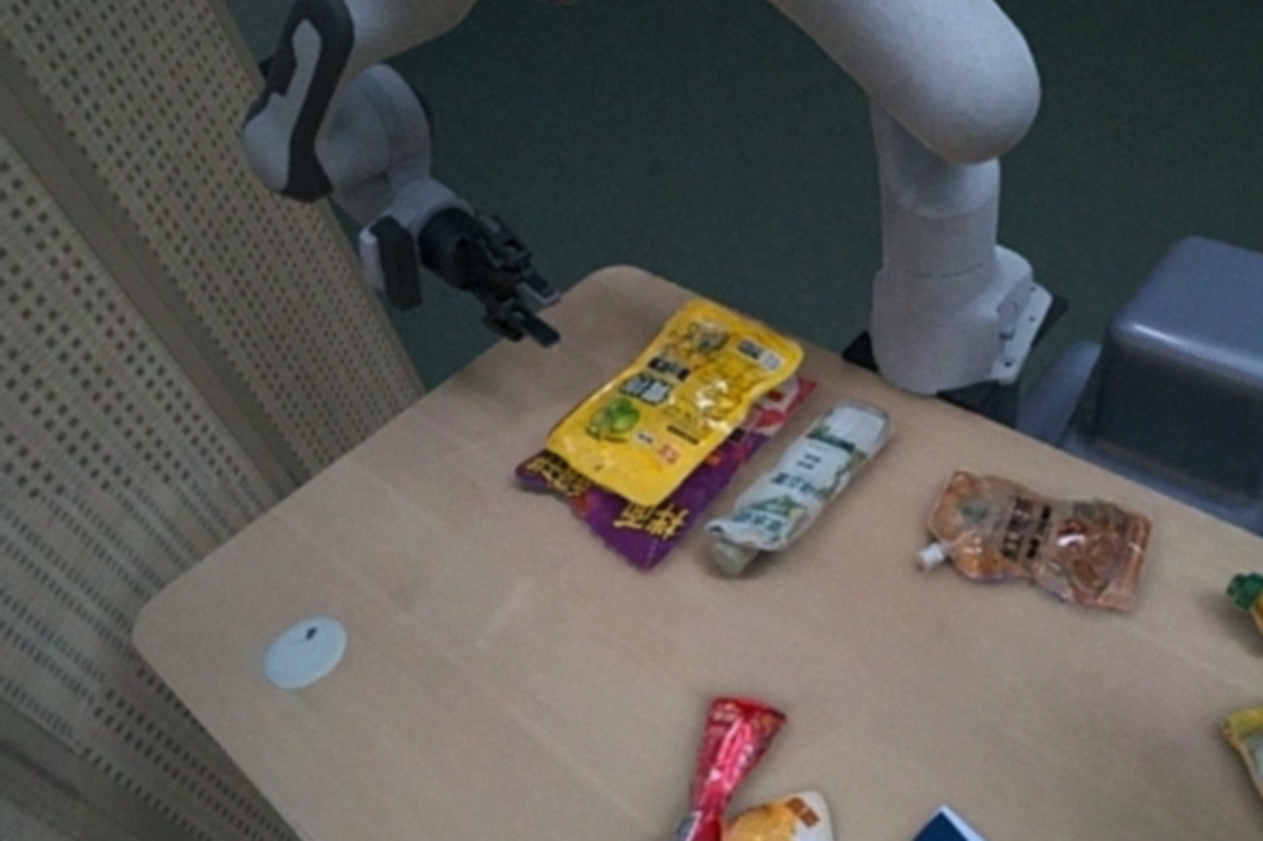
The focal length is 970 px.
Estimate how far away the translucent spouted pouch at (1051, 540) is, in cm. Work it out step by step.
True size ~ 18.7 cm
Edge pixels: (932, 511), (1142, 563)
Size in the image = sqrt((1142 - 932)**2 + (563 - 511)**2) = 216 px
Depth = focal length * true size / size in the image = 970 * 18.7 / 216 = 84.0 cm
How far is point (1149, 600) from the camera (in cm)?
82.9
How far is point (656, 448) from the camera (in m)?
0.940
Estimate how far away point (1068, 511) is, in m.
0.860
